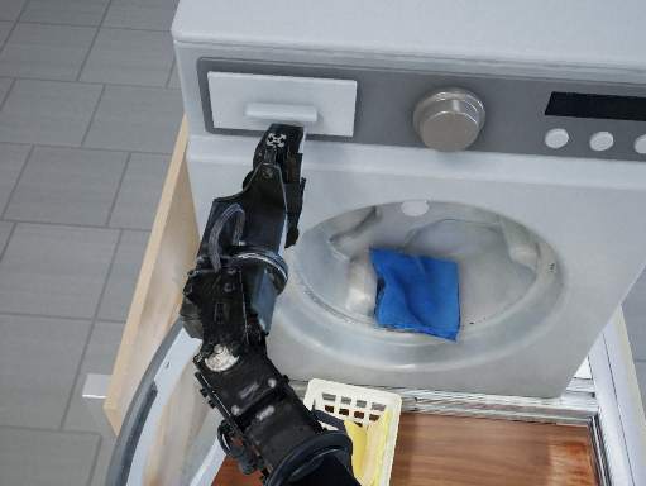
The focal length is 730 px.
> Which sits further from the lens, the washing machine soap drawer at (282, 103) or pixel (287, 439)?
The washing machine soap drawer at (282, 103).
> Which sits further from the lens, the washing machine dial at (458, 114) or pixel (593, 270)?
Pixel (593, 270).
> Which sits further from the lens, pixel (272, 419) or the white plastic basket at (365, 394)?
The white plastic basket at (365, 394).
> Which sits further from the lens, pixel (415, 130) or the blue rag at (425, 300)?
The blue rag at (425, 300).
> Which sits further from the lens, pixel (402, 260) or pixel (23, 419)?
Pixel (23, 419).
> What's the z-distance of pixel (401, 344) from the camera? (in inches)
30.9 in.
